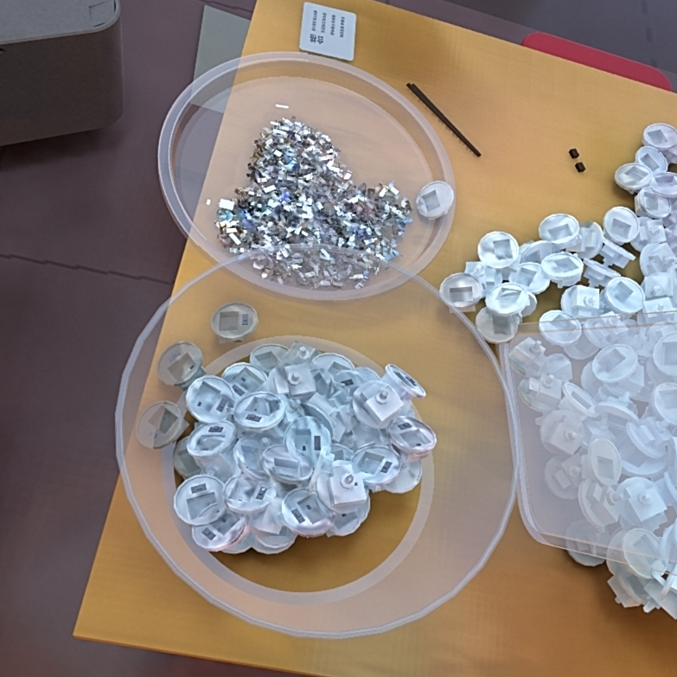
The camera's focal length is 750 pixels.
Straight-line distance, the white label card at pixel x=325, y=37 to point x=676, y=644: 57.1 cm.
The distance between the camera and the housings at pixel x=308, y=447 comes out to 46.4 cm.
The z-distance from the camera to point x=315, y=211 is 58.4 cm.
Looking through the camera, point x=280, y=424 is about 46.5 cm away.
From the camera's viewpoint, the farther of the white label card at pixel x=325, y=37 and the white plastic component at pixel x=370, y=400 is the white label card.
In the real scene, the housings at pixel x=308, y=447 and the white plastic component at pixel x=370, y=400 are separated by 4.9 cm, point to point.
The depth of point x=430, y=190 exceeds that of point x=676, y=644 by 10.7 cm.
